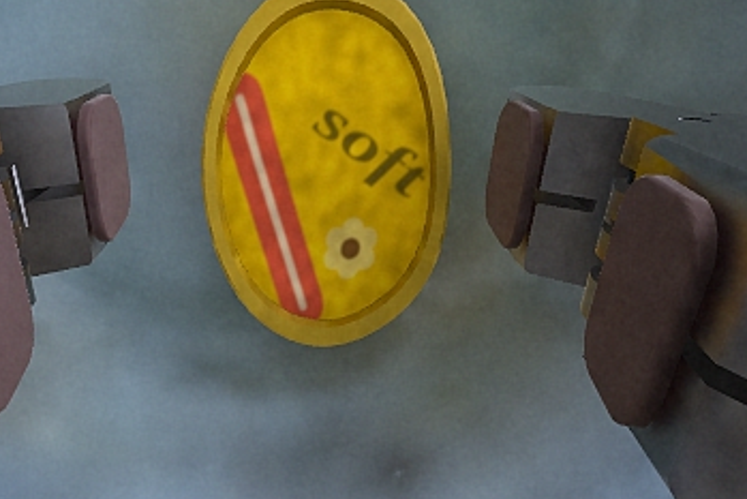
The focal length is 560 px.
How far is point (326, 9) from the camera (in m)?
0.149
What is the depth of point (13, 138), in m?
0.103
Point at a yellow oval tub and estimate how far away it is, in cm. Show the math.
Pixel: (305, 236)
Opposite edges: (201, 160), (451, 160)
Apparent size = 451 − 201 = 250 px
Real size ≈ 6.9 cm
Depth = focal length × real size / apparent size = 560 × 6.9 / 250 = 15.5 cm
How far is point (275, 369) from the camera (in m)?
0.194
